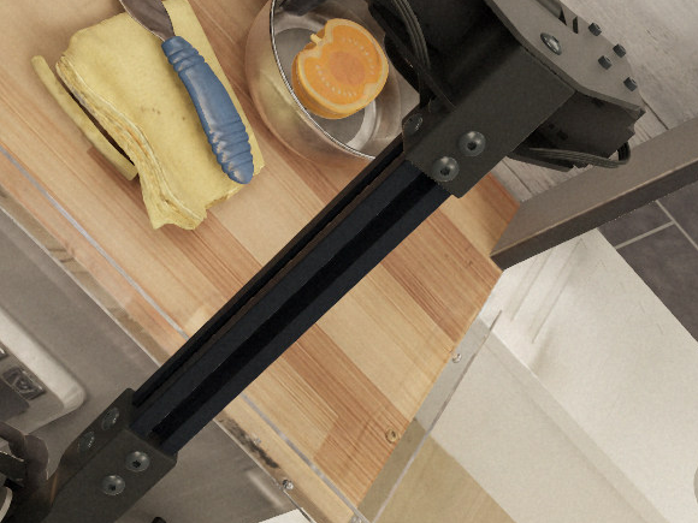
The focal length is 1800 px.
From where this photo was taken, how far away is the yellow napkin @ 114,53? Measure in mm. 900 mm.
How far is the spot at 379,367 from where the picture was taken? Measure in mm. 954 mm.
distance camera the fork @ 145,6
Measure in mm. 921 mm.
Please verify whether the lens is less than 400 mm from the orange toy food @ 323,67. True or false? False.
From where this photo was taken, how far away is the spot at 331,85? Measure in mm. 950 mm.
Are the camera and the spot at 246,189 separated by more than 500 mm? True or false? True.
